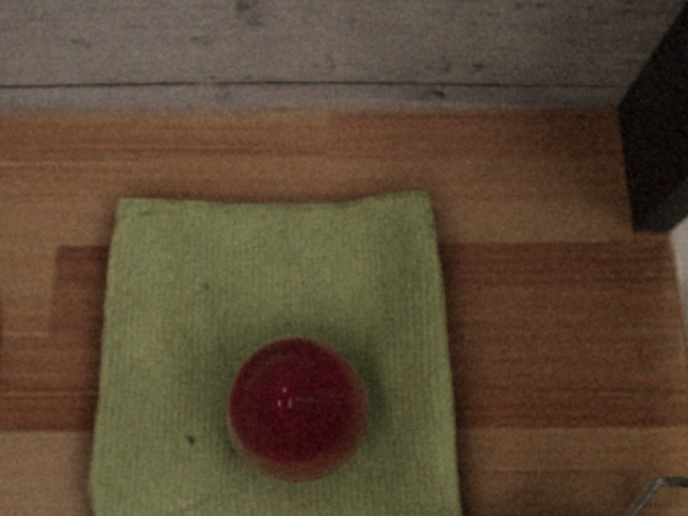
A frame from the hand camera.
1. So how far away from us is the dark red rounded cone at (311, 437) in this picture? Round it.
18 centimetres.
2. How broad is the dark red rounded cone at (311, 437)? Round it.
4 centimetres.
